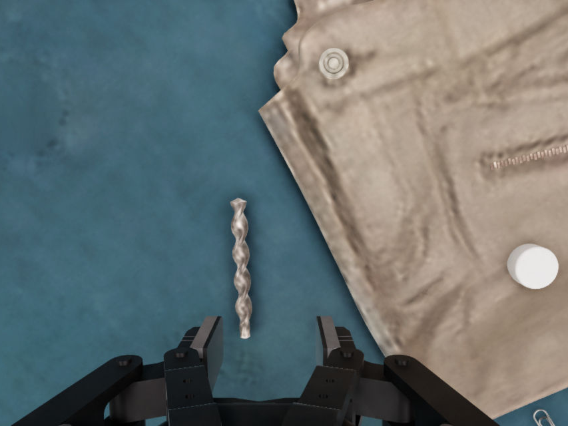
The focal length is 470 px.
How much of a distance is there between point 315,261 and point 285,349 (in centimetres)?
5.5

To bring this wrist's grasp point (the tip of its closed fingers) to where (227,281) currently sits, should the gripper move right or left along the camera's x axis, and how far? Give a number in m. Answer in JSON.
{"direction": "left", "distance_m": 0.026}

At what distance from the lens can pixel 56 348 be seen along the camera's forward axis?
0.28 meters

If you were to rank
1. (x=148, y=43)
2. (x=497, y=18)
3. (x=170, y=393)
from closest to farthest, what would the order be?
(x=170, y=393) → (x=497, y=18) → (x=148, y=43)

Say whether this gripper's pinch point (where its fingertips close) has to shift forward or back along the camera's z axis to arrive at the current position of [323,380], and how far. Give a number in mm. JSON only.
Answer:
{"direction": "back", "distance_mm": 70}

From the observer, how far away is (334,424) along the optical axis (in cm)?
11.4

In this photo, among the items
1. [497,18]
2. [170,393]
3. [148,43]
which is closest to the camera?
[170,393]

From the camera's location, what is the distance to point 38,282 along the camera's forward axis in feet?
0.90

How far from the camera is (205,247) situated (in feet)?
0.88

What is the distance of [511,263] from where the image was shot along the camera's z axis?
235 millimetres

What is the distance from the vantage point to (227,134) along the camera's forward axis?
261 mm

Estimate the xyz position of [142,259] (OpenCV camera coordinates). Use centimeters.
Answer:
(-8.0, 2.6, 27.0)

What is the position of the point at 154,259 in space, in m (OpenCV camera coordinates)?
(-0.073, 0.027, 0.270)

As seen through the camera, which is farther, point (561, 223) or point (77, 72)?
point (77, 72)

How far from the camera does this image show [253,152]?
10.31 inches

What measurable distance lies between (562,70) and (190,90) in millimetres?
190

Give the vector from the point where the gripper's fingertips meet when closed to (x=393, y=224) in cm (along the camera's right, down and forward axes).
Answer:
(6.3, -5.1, 3.2)

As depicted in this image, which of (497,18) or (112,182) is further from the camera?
(112,182)

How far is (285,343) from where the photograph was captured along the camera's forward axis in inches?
10.81

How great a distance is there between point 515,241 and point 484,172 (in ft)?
0.13

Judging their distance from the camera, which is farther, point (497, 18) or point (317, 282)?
point (317, 282)

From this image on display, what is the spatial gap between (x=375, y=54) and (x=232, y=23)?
3.13 inches

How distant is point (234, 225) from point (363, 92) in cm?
9.7

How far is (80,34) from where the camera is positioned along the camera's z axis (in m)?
0.26

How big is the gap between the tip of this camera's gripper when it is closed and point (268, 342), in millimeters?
69

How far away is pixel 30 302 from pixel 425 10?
0.27 metres

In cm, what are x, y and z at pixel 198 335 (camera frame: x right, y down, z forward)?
(-3.4, 4.9, 18.7)
